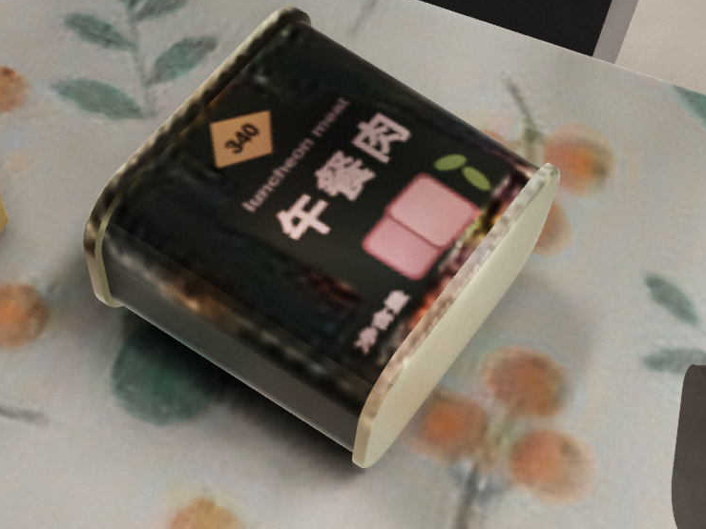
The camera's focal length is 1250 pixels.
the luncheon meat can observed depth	30.9 cm
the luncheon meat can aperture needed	10.0 cm
